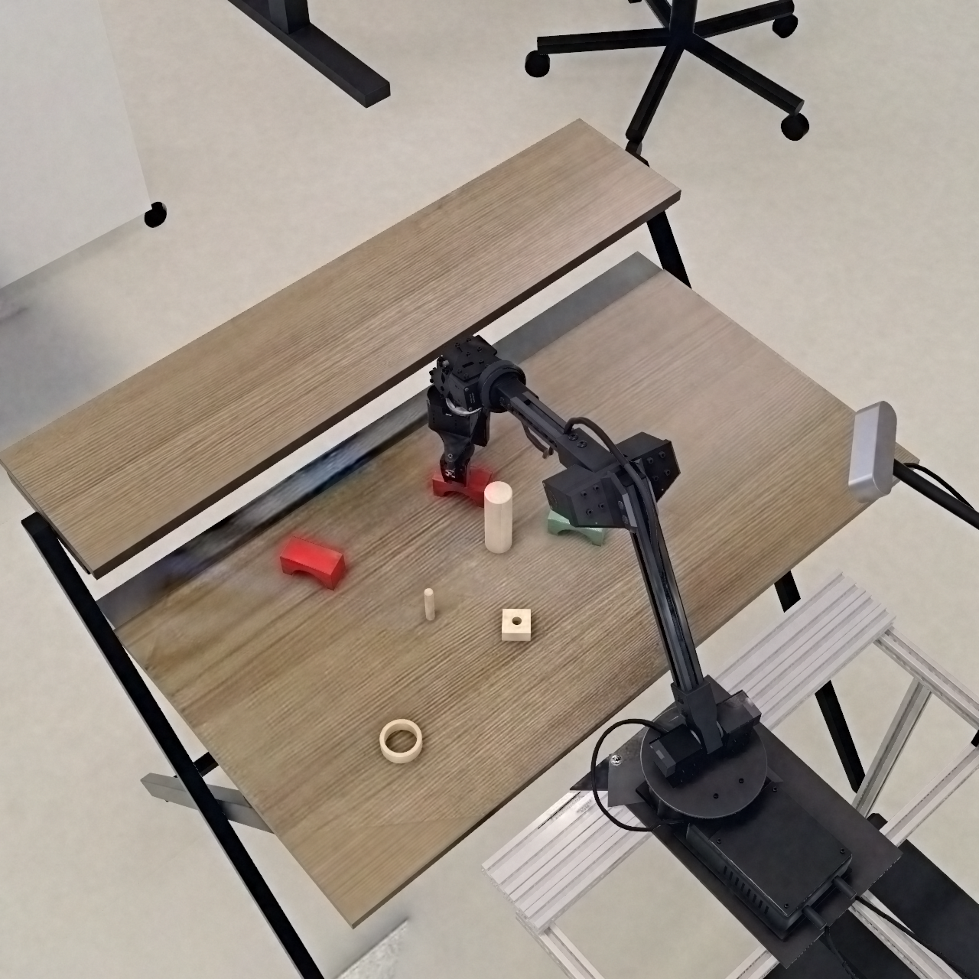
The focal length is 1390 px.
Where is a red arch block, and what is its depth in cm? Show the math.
Position in the image: (324, 569)
Edges: (282, 551), (343, 573)
Apparent span = sqrt((343 - 282)^2 + (573 - 551)^2) = 65 px
Actual span: about 6.8 cm
Depth = focal length * actual span / apparent span = 1390 * 6.8 / 65 = 145.4 cm
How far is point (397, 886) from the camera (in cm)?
125.9
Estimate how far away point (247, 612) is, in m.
1.435
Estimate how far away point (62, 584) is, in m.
1.373
